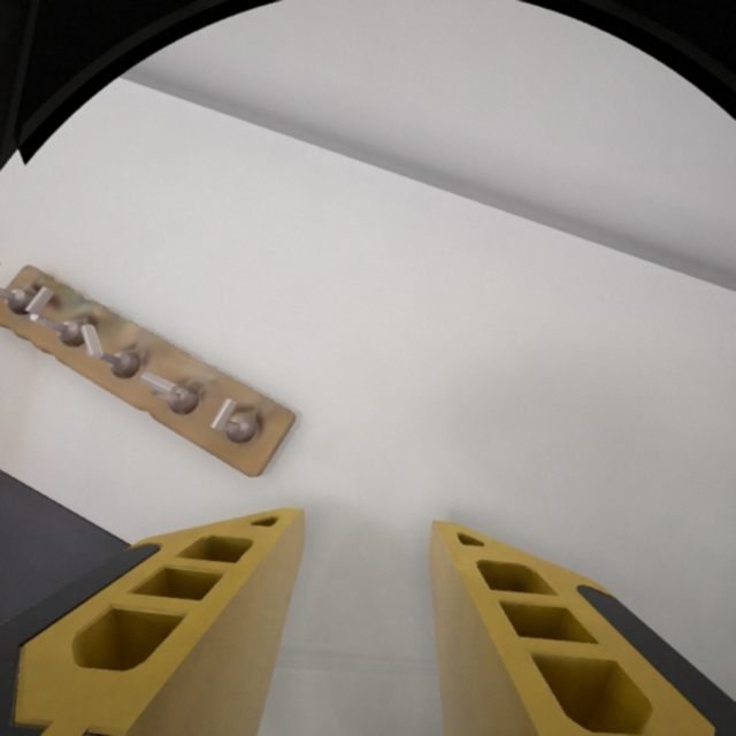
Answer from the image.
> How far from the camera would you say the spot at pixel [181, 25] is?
12 millimeters.
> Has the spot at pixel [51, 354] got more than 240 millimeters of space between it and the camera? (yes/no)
no
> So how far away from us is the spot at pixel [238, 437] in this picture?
That's 104 millimeters.
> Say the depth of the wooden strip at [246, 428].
Around 104 millimeters.
